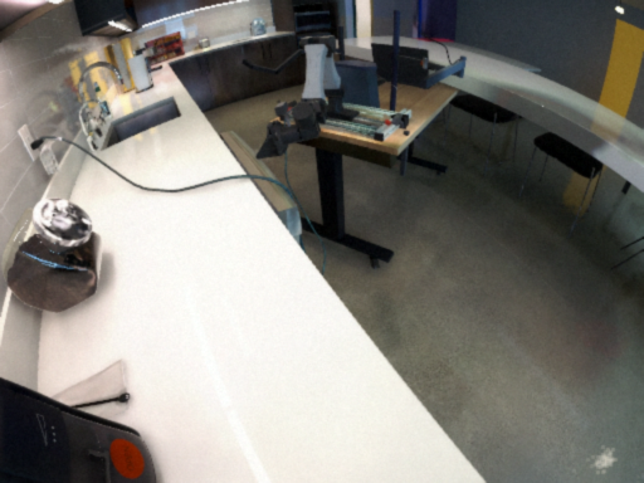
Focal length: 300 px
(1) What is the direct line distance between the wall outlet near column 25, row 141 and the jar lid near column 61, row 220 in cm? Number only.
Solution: 50.0
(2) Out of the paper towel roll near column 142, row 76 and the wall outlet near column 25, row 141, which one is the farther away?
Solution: paper towel roll
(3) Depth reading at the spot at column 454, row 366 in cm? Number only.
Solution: 115.1
